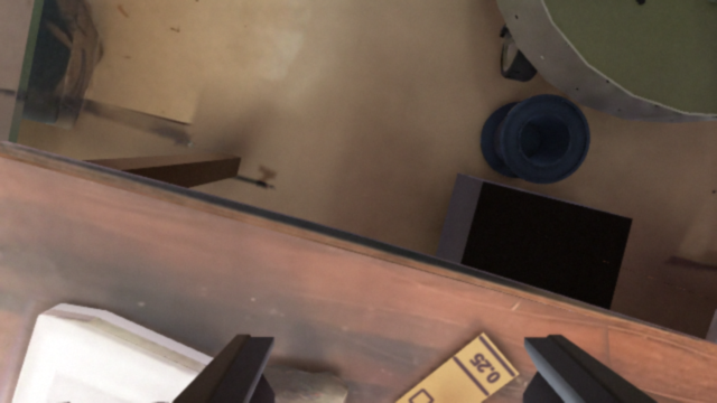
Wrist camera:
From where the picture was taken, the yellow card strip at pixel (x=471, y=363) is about 29 cm away.
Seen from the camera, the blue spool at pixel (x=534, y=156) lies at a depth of 100 cm.
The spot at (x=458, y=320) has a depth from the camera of 29 cm.
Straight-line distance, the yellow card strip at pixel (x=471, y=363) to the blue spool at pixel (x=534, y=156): 79 cm.
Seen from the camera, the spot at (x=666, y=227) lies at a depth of 104 cm.
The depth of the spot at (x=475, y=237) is 81 cm.
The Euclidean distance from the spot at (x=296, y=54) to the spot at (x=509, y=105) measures 43 cm.
